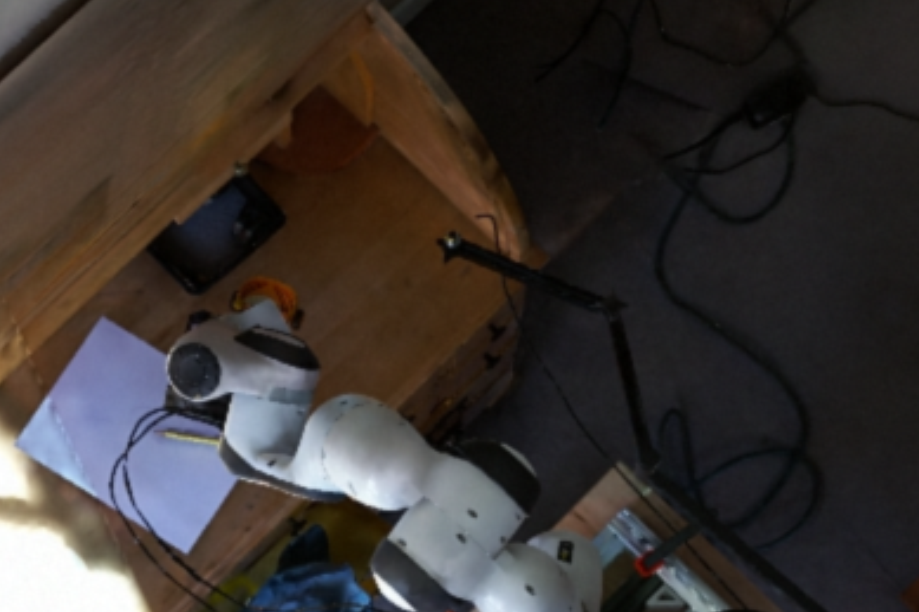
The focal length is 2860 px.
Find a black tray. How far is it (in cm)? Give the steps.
Location: (197, 235)
Endpoints: (168, 274), (266, 192)
Apparent size = √((266 − 168)² + (274 − 192)²) = 128 px
True size ≈ 17.5 cm
Distance = focal length × true size / apparent size = 2860 × 17.5 / 128 = 391.0 cm
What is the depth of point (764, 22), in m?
4.905
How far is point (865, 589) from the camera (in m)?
4.722
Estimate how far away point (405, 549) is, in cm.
319.1
